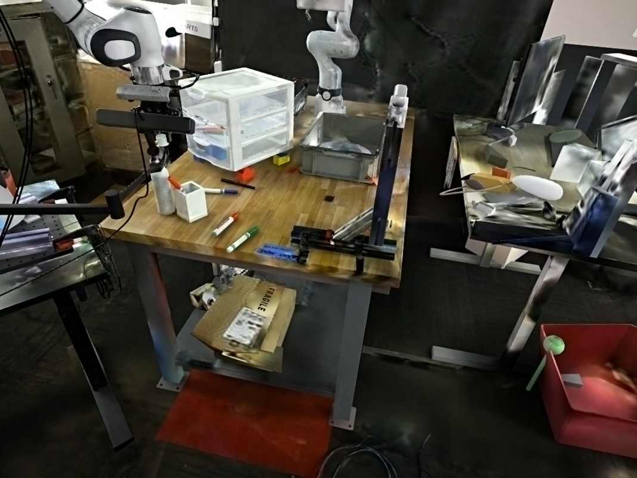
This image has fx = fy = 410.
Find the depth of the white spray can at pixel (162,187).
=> I'd estimate 1.23m.
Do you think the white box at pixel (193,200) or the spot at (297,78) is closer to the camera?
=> The white box at pixel (193,200) is closer to the camera.
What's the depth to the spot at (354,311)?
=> It's 1.22m away.
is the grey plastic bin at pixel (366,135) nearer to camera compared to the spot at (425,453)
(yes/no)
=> No
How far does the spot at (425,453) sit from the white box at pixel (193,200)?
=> Just about 1.20m.
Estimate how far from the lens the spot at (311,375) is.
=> 1.53m, roughly.
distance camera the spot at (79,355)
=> It's roughly 1.40m from the lens.
